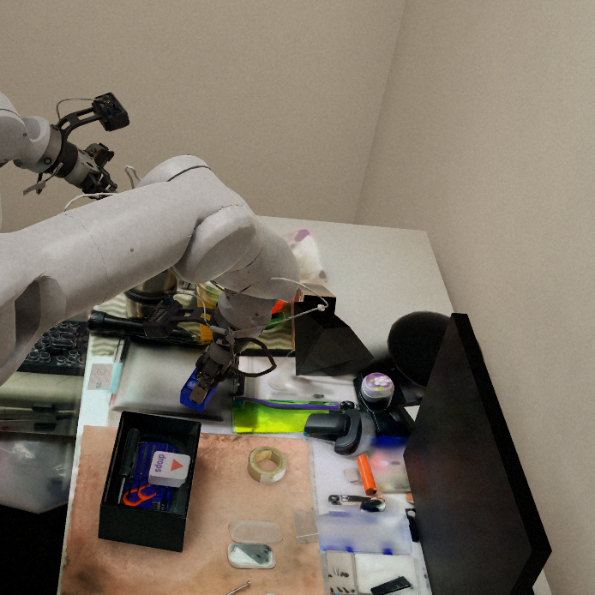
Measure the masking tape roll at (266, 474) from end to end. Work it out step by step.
Physical span ~ 6.0 cm
Opposite edges: (263, 483), (270, 446)
Span in the image = sqrt((270 - 263)**2 + (483 - 446)**2) = 38 px
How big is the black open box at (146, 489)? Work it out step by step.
Physical span ~ 18.7 cm
Opposite edges: (138, 545), (158, 415)
Span in the image = sqrt((158 - 138)**2 + (545 - 415)**2) = 132 px
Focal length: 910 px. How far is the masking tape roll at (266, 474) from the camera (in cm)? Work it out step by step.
Distance from the camera = focal length * physical span / span in the image = 910 * 6.0 / 38 = 143.7 cm
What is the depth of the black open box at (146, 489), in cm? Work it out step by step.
Distance from the camera = focal length * physical span / span in the image = 910 * 18.7 / 132 = 128.9 cm
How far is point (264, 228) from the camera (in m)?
1.099
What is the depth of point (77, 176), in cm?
137.5
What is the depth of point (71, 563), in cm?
119.5
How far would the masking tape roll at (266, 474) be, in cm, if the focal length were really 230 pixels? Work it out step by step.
Distance from the camera = focal length * physical span / span in the image = 230 * 6.0 / 38 = 36.3 cm
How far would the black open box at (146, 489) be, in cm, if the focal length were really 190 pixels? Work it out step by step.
Distance from the camera = focal length * physical span / span in the image = 190 * 18.7 / 132 = 26.9 cm
